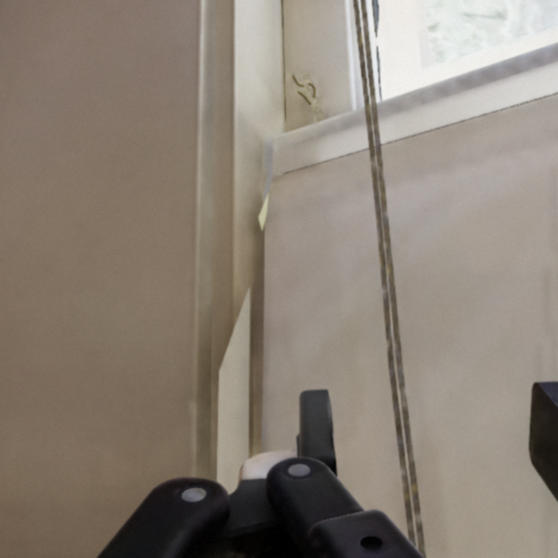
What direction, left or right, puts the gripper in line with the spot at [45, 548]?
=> left
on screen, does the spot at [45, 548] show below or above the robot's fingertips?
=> below
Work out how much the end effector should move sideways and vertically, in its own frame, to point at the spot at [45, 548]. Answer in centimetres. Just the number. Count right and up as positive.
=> (-13.4, -9.4)
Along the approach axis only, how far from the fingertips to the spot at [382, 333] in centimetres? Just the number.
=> 7.9
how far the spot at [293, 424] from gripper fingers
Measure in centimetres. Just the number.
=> 9.0
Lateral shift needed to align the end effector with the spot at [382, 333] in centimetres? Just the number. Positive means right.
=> -0.2
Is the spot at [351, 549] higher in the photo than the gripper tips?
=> no
